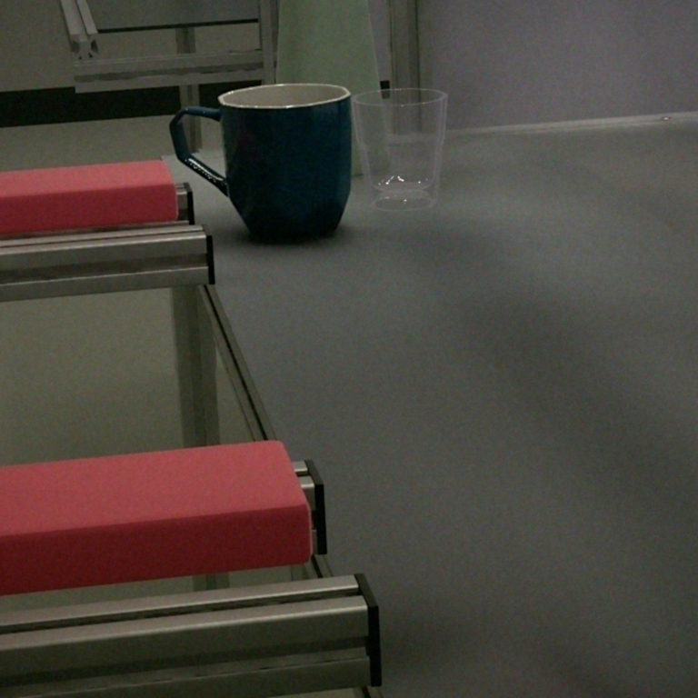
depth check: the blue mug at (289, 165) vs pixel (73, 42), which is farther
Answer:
pixel (73, 42)
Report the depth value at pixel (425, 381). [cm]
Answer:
104.6
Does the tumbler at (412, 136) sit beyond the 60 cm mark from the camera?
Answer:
yes
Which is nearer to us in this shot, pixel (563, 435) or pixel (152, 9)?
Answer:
pixel (563, 435)
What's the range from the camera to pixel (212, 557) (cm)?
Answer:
74.0
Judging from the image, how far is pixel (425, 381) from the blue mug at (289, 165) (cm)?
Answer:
29.7
